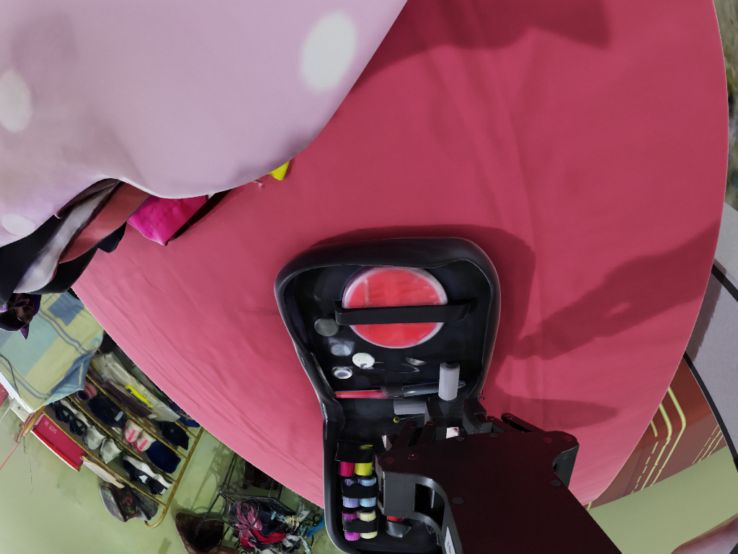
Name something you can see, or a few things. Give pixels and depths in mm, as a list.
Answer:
- small hollow cylinder (450, 389): 194 mm

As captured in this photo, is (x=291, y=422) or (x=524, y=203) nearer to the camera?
(x=524, y=203)

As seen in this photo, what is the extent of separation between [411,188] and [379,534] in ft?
0.845

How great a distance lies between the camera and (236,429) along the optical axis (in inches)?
12.31

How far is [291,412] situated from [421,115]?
255 millimetres

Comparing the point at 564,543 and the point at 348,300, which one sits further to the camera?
the point at 348,300

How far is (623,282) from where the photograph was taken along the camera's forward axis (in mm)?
156

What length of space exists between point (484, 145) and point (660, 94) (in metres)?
0.099

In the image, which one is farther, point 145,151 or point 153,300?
point 153,300

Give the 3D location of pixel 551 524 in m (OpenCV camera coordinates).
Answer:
(0.054, 0.073, 0.066)

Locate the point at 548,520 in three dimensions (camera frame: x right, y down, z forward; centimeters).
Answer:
(5.4, 7.3, 6.9)

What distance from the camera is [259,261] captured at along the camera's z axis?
0.577ft

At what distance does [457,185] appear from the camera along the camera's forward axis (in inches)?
5.49

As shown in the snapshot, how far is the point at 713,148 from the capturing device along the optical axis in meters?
0.098

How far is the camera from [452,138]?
127 mm

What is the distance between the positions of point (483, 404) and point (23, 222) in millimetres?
284

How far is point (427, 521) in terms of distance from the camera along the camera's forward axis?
102 millimetres

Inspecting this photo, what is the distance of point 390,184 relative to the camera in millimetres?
143
